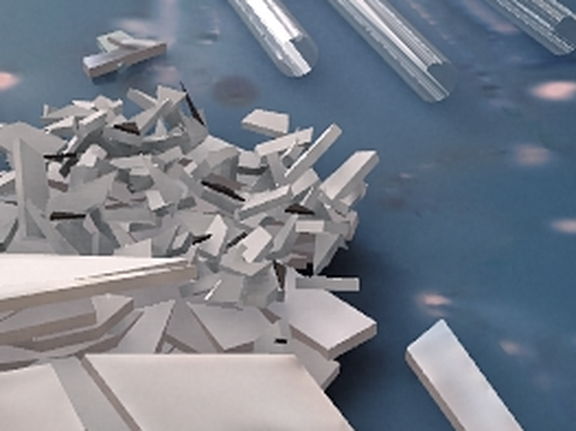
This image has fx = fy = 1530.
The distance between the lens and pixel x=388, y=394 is 0.200 m.
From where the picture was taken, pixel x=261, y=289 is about 0.200 m away.
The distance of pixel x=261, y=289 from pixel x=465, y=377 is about 0.029 m.
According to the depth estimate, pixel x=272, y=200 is 0.210 m from the camera.
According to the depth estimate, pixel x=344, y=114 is 0.260 m from the camera.
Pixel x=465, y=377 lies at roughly 0.199 m from the camera.
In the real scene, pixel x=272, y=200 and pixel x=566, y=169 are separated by 0.060 m, point to point.
